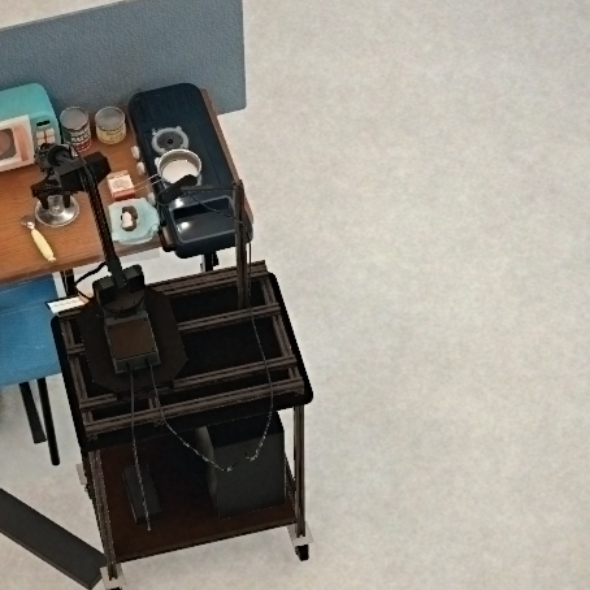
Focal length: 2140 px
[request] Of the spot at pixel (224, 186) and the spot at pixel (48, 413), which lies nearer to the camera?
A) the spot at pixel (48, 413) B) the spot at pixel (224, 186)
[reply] B
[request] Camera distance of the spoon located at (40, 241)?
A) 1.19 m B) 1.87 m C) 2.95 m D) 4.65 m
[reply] D
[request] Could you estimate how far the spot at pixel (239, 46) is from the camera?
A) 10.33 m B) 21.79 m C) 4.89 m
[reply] C
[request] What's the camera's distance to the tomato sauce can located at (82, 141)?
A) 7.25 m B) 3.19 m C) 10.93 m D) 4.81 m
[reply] D
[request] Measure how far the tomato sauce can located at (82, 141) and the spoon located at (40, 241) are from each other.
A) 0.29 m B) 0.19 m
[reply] A
